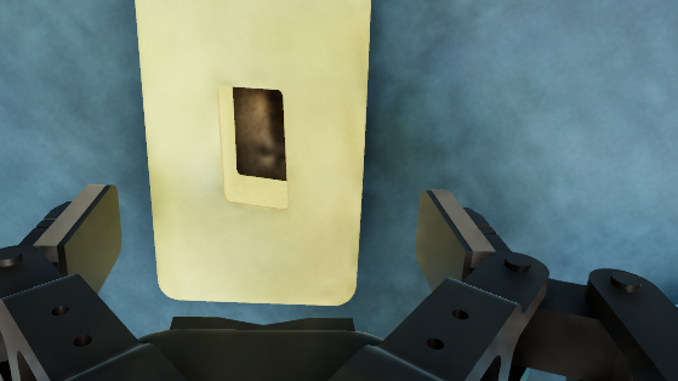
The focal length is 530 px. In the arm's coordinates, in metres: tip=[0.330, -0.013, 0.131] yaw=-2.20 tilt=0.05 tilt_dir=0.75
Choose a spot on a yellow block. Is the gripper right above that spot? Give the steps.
Yellow block: at (234, 194)
Spot straight below the gripper: (277, 165)
Offset right in the image ≈ -0.014 m
Offset up in the image ≈ -0.005 m
Image right, in the arm's axes = (cos(yaw), sin(yaw)) = (cos(-2.20), sin(-2.20)) = (-0.589, -0.808)
Image up, in the arm's axes = (-sin(yaw), cos(yaw)) = (0.808, -0.589)
Move = offset right × image right + offset up × image up = -0.014 × (-0.589, -0.808) + (-0.005) × (0.808, -0.589) = (0.004, 0.014) m
New position = tip + move = (0.330, -0.013) + (0.004, 0.014) = (0.334, 0.001) m
Length of the move = √(0.004² + 0.014²) = 0.015 m
Lined up (within 0.02 m)? 0.015 < 0.02, so yes
